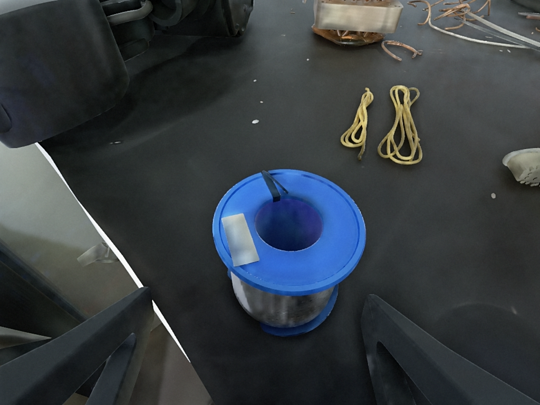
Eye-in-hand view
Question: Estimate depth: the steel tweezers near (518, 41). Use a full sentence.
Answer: Seen from the camera, the steel tweezers near (518, 41) lie at a depth of 29.6 centimeters.

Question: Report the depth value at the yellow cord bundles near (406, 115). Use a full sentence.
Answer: The distance between the camera and the yellow cord bundles near (406, 115) comes out to 20.6 centimeters.

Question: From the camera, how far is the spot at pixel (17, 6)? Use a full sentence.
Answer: The distance from the camera to the spot at pixel (17, 6) is 12.8 centimeters.

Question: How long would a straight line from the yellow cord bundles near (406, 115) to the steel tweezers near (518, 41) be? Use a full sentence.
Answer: Between the yellow cord bundles near (406, 115) and the steel tweezers near (518, 41), the distance is 20.4 centimeters.

